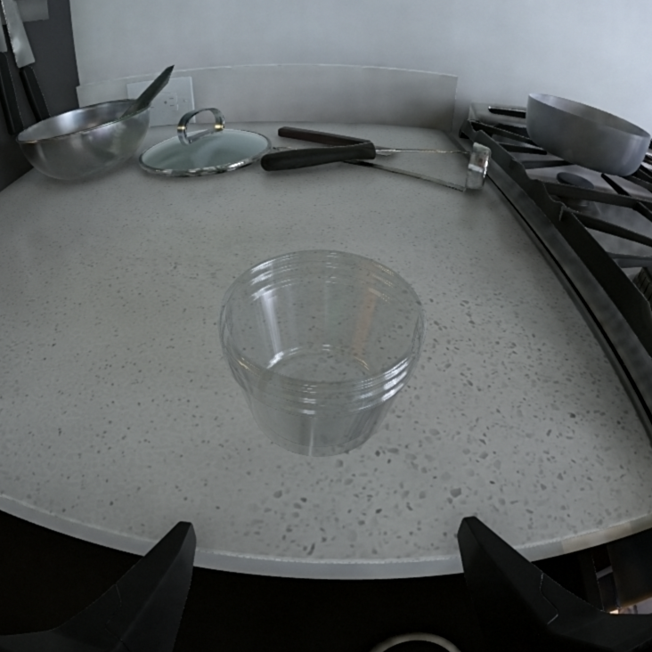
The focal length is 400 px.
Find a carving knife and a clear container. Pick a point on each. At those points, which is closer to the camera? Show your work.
Carving knife: pixel (0, 75), depth ≈ 38.0 cm
Clear container: pixel (308, 321), depth ≈ 21.0 cm
Compare the depths: 21.0 < 38.0
Closer: clear container
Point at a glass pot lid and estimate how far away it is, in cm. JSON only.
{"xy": [219, 158], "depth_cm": 43.6}
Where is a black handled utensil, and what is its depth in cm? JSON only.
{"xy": [305, 156], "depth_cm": 42.9}
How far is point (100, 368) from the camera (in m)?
0.210
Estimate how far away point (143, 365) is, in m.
0.213
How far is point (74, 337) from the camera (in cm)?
22.9
